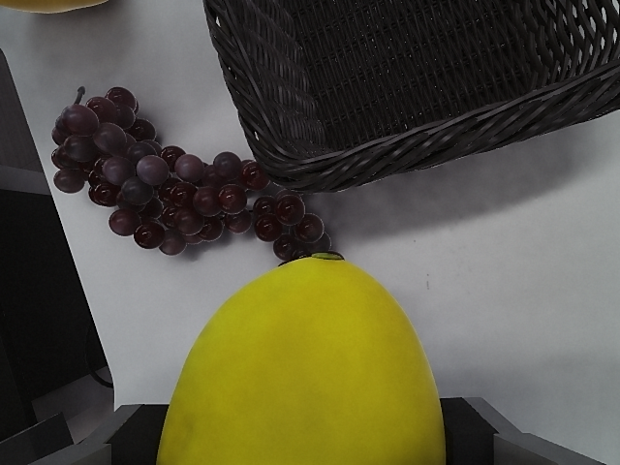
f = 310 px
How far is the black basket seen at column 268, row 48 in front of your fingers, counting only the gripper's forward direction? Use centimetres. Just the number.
8.8
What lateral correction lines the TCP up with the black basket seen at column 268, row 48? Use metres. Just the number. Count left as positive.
+0.018
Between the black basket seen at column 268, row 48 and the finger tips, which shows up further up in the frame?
the black basket seen at column 268, row 48
